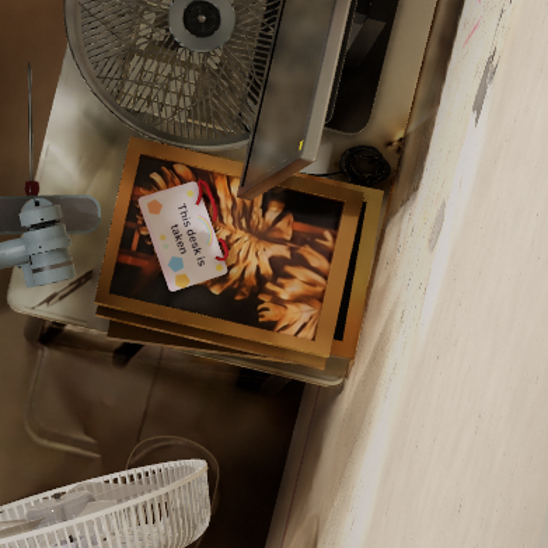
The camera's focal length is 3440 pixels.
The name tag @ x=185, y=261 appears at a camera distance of 450 centimeters.
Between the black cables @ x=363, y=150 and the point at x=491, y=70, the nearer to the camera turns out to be the point at x=491, y=70.
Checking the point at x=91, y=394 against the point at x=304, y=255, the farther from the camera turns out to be the point at x=91, y=394.
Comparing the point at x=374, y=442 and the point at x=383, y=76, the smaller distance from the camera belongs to the point at x=374, y=442.
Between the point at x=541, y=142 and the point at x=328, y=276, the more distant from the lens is the point at x=328, y=276.
